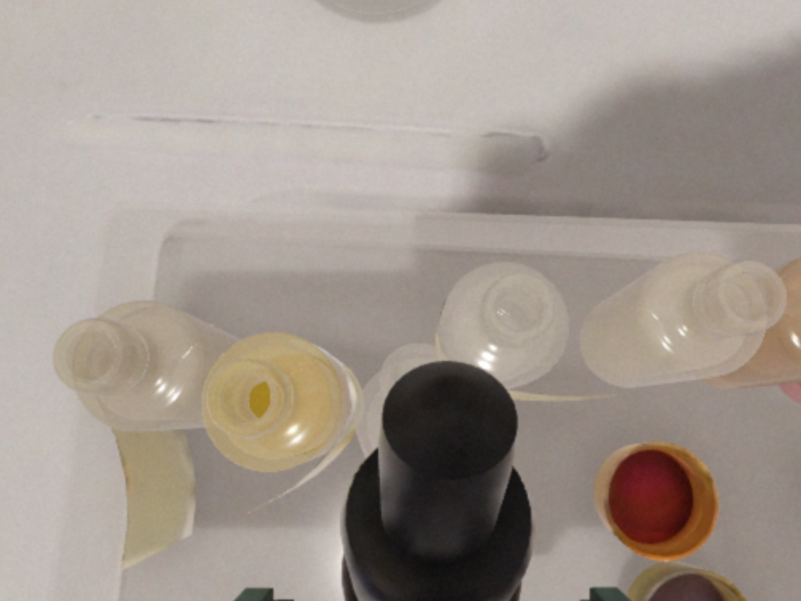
The small milky white bottle at (677, 339) — real length (mm)? 45 mm
Looking at the picture, what's the actual width of the small milky white bottle at (677, 339) (mm)? 24 mm
In this picture, how far from the camera is the small clear bottle at (498, 337) (mm)? 79 mm
